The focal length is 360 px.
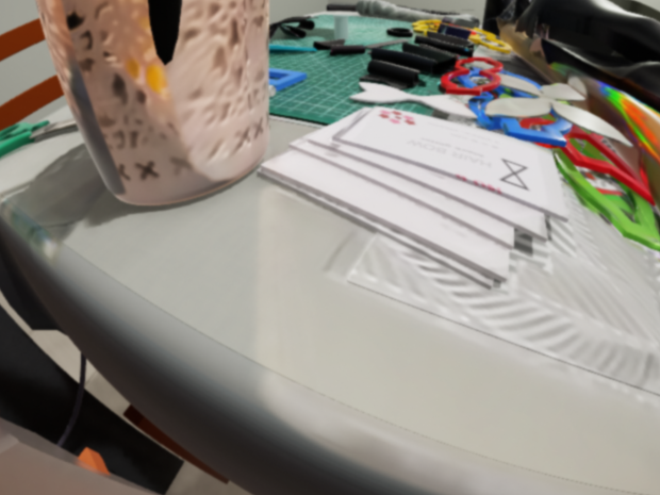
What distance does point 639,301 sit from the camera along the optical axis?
0.302 feet

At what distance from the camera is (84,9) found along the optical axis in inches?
2.77

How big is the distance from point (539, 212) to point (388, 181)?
0.189 feet

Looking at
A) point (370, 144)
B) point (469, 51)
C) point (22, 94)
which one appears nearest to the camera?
point (370, 144)

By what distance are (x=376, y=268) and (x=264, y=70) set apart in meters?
0.087

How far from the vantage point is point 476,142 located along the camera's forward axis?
148 millimetres

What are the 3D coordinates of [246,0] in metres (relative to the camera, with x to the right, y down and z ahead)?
(-0.028, -0.082, 0.096)

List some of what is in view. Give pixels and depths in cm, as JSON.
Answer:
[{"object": "pink lace pattern holder", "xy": [93, 20], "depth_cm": 7.4}, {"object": "white business card", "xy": [435, 150], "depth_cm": 13.9}, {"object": "white bow cutout", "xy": [380, 95], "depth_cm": 20.3}]

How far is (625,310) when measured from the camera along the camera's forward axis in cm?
9.0

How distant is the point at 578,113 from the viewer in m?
0.176

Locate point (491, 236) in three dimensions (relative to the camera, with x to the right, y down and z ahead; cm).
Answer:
(5.2, -0.4, 10.7)

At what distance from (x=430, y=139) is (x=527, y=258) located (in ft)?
0.221

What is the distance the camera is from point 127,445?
1.654 ft

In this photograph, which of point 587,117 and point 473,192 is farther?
point 587,117

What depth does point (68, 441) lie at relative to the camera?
37.3 cm

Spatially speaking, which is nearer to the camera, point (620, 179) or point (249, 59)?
point (249, 59)

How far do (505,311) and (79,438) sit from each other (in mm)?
594

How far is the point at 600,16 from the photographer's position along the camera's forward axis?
0.621 feet
